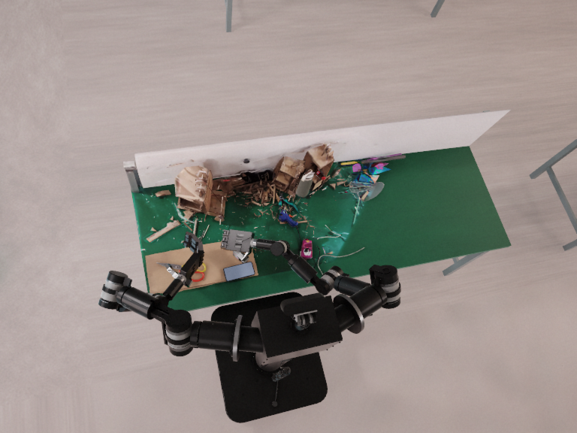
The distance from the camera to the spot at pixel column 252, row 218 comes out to 258 centimetres.
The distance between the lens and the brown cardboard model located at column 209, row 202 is 251 centimetres.
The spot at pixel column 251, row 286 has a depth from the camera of 243 centimetres.
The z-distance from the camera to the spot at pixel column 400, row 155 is 288 centimetres.
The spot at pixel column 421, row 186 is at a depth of 282 centimetres.
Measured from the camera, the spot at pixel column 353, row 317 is 180 centimetres away.
